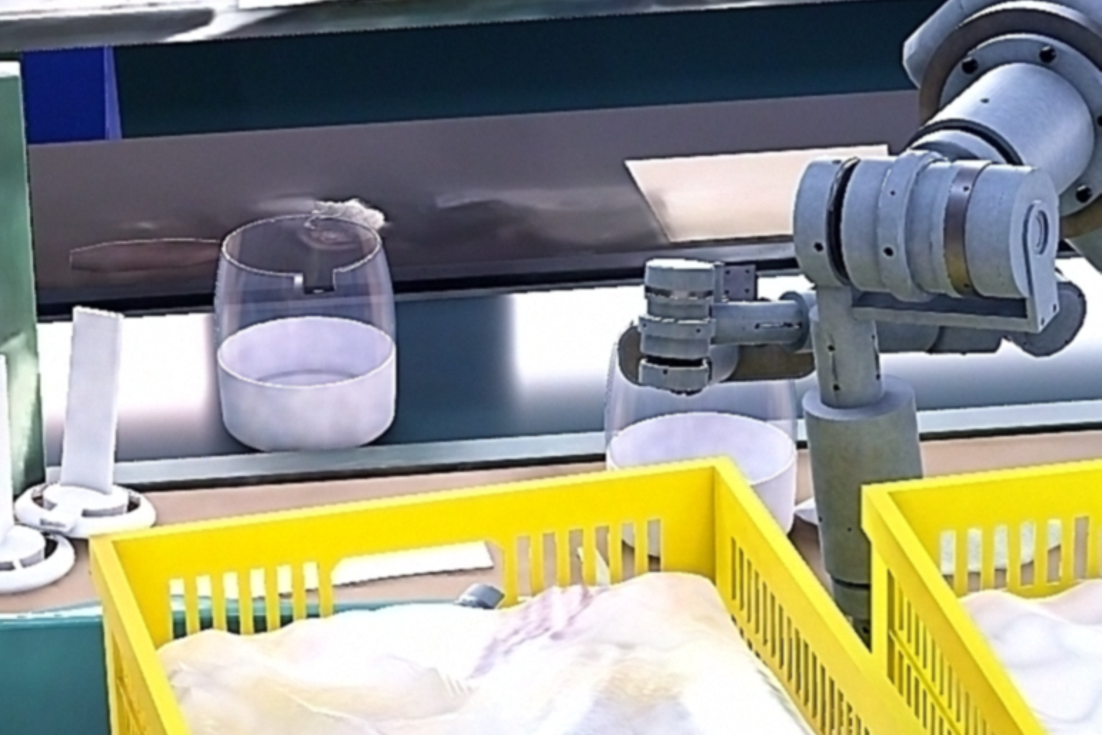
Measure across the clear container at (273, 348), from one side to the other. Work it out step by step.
Real size: about 15.5 cm
Edges: (216, 338), (395, 327)
Apparent size = sqrt((395 - 216)^2 + (338 - 327)^2) = 179 px
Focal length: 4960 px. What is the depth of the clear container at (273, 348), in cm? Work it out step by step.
Distance = focal length * real size / apparent size = 4960 * 15.5 / 179 = 429.5 cm
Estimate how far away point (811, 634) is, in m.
3.00
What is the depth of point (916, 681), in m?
3.07
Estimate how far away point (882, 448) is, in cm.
324.6
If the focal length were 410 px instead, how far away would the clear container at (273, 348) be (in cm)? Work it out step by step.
Distance = focal length * real size / apparent size = 410 * 15.5 / 179 = 35.5 cm
